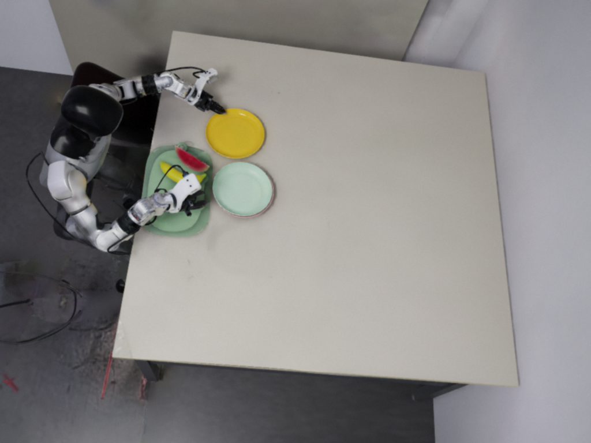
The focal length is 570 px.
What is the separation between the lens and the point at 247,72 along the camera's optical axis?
2071mm

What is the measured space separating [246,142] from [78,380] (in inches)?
46.94

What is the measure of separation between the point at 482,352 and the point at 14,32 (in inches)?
94.64

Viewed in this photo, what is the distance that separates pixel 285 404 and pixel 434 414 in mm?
631

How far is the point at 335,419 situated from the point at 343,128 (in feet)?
3.900

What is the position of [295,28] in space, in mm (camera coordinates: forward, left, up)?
(2438, 1, 821)

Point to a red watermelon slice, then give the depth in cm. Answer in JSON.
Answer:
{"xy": [188, 162], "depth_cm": 185.4}

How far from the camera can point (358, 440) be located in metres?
2.330

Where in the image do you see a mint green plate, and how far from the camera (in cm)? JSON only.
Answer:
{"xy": [254, 187], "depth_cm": 186.8}

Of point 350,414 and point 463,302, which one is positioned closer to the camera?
point 463,302

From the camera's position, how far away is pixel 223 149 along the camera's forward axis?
192.0 centimetres

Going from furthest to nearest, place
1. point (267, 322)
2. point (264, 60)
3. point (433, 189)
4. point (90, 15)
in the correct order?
point (90, 15), point (264, 60), point (433, 189), point (267, 322)

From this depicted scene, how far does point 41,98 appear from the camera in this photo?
9.162 feet

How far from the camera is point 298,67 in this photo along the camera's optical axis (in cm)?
211.3

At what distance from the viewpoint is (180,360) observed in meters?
1.623

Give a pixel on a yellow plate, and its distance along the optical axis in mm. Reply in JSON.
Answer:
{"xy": [247, 138], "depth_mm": 1949}

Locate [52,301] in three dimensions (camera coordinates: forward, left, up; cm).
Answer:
(239.7, 101.5, -33.7)

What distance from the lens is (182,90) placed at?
1829 millimetres

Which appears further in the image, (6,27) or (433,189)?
(6,27)

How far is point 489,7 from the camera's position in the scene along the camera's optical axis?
227.6 centimetres
